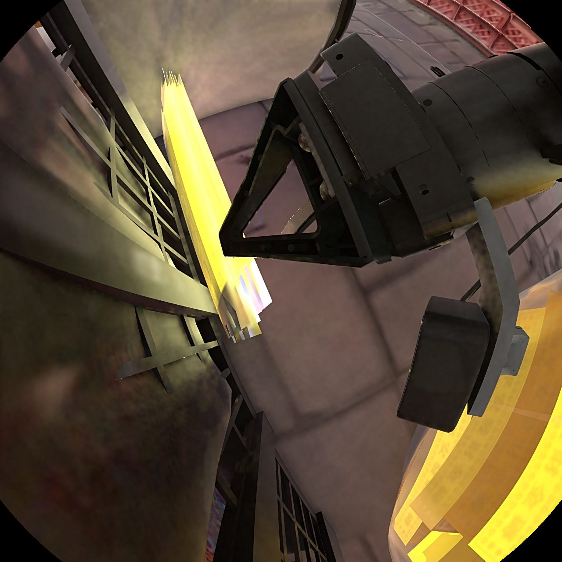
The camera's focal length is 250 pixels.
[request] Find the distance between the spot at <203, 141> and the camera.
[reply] Approximately 15.2 centimetres.
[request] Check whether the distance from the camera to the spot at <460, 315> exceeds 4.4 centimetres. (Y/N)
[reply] Y.
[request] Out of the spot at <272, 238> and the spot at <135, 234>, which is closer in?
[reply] It looks like the spot at <272, 238> is nearer.
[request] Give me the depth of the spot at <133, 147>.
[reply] Close to 13.9 centimetres.
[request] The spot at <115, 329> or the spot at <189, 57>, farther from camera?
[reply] The spot at <189, 57> is the farther one.
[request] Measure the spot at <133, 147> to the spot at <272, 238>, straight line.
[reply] Roughly 14.3 centimetres.
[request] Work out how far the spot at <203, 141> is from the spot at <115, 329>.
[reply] Just about 14.6 centimetres.
